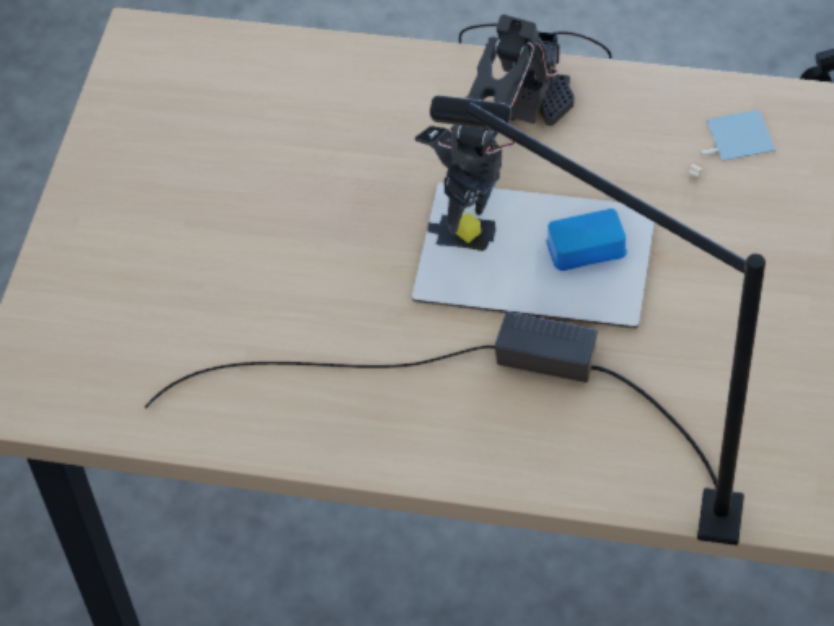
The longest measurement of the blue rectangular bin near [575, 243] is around 0.1 metres.
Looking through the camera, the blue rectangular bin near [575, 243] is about 2.7 metres away.
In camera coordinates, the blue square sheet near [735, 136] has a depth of 2.8 metres.
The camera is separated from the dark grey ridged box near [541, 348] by 2.6 metres.
